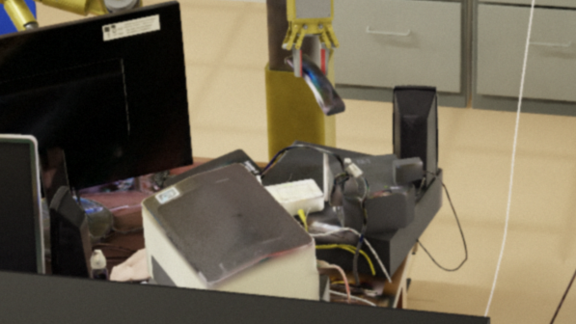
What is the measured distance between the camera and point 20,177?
4.191 meters

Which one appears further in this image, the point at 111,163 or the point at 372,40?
the point at 372,40

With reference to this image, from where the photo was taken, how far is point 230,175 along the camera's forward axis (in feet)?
13.776

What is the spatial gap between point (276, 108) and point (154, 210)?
102.3cm

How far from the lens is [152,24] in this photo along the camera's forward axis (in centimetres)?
449.8

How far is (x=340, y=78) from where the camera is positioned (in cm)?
656.0

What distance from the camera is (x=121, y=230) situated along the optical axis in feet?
15.001

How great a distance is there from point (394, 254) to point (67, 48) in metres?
0.798

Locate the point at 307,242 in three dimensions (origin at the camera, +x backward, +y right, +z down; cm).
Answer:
(-397.5, 3.6, 14.9)

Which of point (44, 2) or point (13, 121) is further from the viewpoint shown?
point (44, 2)

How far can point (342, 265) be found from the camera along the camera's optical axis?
4.419 metres

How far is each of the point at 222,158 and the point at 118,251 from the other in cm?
36.9

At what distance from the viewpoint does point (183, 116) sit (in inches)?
181.54

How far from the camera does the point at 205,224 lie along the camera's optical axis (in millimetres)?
4067

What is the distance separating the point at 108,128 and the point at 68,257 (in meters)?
0.330

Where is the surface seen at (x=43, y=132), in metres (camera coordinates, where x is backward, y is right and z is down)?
(-4.474, -0.508, -0.061)

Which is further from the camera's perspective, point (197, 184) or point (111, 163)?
point (111, 163)
